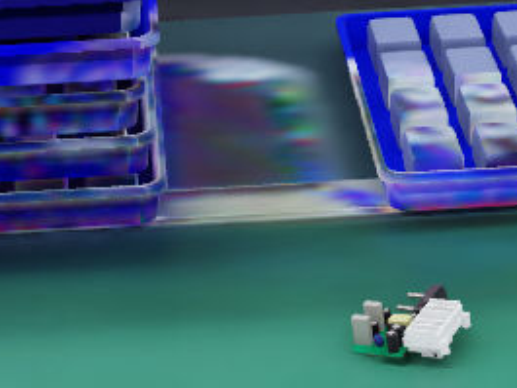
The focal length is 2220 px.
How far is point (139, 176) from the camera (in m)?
1.74
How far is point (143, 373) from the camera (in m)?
1.48
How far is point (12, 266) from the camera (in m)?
1.63
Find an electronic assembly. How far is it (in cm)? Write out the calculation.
Pixel: (430, 320)
Edge pixels: (351, 321), (470, 321)
Size in the image = 470 - 351 = 119 px
True size ≈ 7.9 cm
Distance from the camera = focal length × true size / size in the image = 2220 × 7.9 / 119 = 147.4 cm
